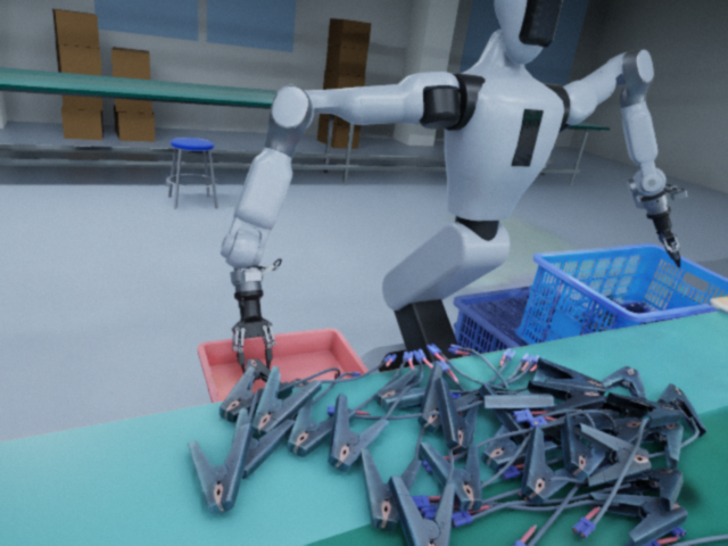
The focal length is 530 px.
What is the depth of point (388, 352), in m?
1.903
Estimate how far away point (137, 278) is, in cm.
282.4
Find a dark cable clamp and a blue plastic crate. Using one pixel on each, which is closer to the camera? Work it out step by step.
Dark cable clamp: pixel (532, 470), depth ~ 73.5 cm
Blue plastic crate: pixel (651, 255), depth ~ 205.4 cm
Compare the depths: 73.5 < 205.4
Answer: dark cable clamp
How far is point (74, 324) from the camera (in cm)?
234.1
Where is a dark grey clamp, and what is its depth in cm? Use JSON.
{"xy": [562, 378], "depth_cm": 98.6}
